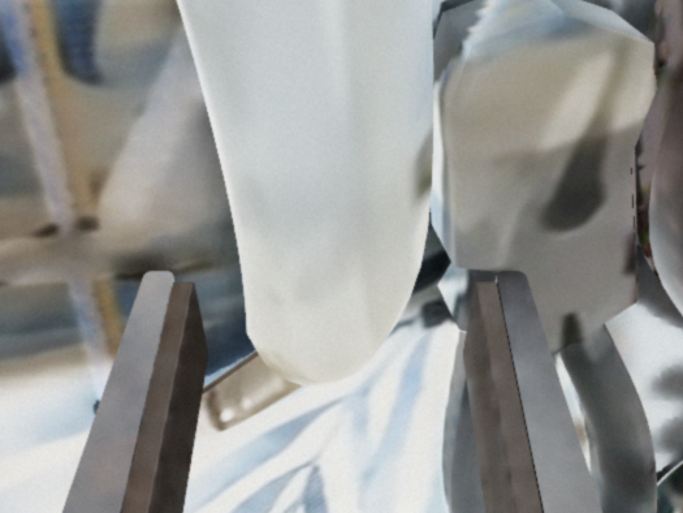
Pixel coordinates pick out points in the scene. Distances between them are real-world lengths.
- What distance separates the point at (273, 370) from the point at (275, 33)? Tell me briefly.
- Just about 65 mm.
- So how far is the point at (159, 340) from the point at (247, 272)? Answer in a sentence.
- It's about 19 mm.
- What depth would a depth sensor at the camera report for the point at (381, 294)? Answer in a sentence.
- It's roughly 109 mm from the lens.
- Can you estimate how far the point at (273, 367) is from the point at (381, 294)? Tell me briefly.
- Straight line: 28 mm.
